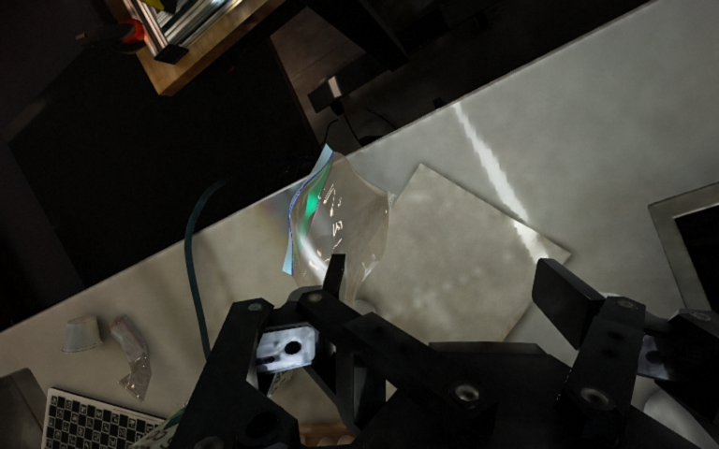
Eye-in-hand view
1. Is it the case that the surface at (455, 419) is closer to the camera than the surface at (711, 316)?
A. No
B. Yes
B
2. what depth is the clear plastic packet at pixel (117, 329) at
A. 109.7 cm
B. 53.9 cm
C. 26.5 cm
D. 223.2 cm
B
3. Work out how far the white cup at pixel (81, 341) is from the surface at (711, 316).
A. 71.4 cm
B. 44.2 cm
A
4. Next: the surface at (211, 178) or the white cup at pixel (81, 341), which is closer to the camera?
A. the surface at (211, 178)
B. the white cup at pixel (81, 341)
B
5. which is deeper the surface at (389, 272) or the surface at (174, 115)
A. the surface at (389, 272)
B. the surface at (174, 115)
B
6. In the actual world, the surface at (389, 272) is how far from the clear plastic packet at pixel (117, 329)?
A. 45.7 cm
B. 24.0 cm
A
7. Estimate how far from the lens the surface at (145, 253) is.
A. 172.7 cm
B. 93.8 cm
A
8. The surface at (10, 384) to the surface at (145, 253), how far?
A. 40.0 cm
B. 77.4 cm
B
